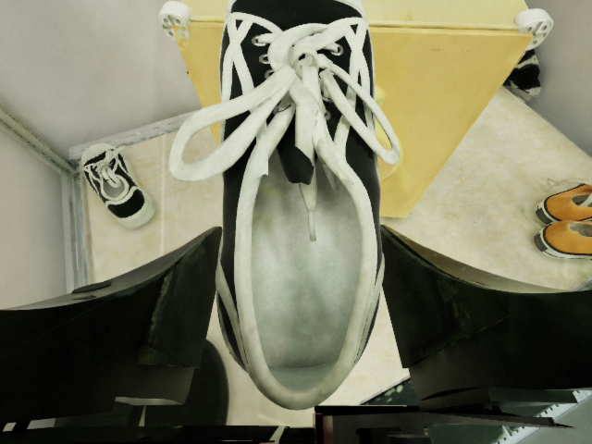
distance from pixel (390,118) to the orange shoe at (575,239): 0.426 metres.
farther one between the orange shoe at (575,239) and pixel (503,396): The orange shoe at (575,239).
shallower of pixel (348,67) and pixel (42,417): Pixel (42,417).
